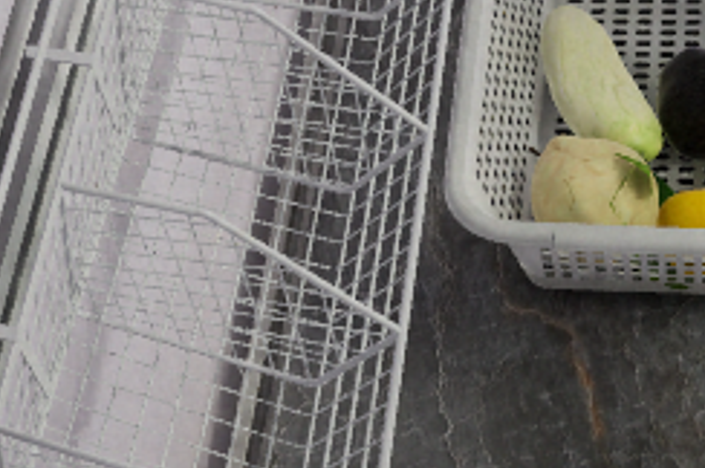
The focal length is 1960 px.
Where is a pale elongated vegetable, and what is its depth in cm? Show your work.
Location: (579, 56)
Edge pixels: (570, 129), (637, 89)
Span in the image = sqrt((637 - 570)^2 + (129 - 89)^2) = 78 px
Real span ≈ 4.9 cm
Distance = focal length * real span / span in the image = 1960 * 4.9 / 78 = 123.1 cm
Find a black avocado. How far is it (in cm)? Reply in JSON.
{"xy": [697, 76], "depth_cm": 120.0}
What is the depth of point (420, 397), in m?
1.16
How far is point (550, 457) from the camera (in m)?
1.12
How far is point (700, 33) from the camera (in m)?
1.29
